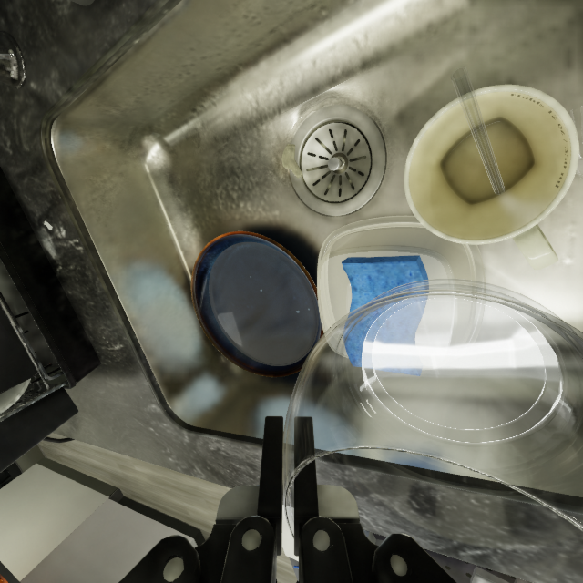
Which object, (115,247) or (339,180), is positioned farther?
(115,247)

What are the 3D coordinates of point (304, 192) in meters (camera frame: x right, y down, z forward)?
(0.016, -0.119, 0.384)

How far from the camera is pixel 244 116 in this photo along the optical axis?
0.375 meters

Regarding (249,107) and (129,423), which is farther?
(129,423)

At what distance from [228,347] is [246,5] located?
16.12 inches

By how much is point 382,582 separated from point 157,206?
485 millimetres

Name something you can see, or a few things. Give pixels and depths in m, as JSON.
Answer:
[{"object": "dark blue plate", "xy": [247, 297], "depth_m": 0.457}, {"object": "clear straw", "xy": [465, 83], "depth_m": 0.169}, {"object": "sink drain strainer", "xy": [339, 180], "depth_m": 0.375}]

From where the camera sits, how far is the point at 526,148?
26.3cm

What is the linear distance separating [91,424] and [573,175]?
735mm

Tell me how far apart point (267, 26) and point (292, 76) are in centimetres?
5.5

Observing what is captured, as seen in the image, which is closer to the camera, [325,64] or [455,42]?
[455,42]

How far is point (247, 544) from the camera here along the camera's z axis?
3.18 inches

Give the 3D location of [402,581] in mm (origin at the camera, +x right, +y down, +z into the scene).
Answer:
(26, 67, 74)

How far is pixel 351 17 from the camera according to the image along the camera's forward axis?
282 millimetres

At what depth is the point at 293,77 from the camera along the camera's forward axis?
33.1 centimetres

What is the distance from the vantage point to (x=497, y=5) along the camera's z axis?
0.801 feet

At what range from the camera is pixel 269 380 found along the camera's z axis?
49.6cm

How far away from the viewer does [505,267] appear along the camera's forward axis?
30.8cm
